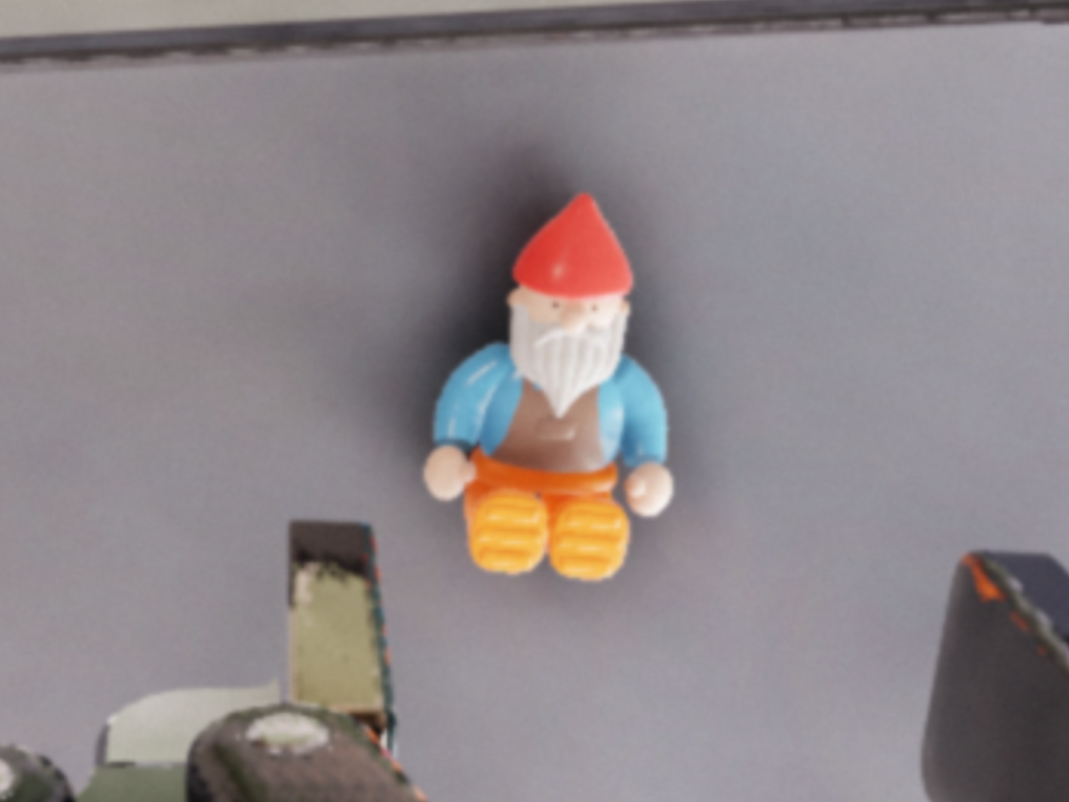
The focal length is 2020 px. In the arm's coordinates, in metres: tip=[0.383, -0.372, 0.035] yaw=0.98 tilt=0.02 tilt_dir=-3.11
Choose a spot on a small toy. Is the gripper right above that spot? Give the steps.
Small toy: at (523, 416)
Going straight down, the gripper lands at: (583, 462)
Error right in the image: about -0.006 m
Error up in the image: about 0.004 m
Image right, in the arm's axes = (cos(yaw), sin(yaw)) = (cos(0.98), sin(0.98)) = (0.557, 0.830)
Image up, in the arm's axes = (-sin(yaw), cos(yaw)) = (-0.830, 0.557)
Move = error right * image right + error up * image up = -0.006 * (0.557, 0.830) + 0.004 * (-0.830, 0.557) = (-0.007, -0.003) m
Goal = tip + move = (0.383, -0.372) + (-0.007, -0.003) = (0.376, -0.375) m
Length of the move = sqrt((-0.007)^2 + (-0.003)^2) = 0.008 m
Lined up (within 0.02 m)? 0.008 < 0.02, so yes
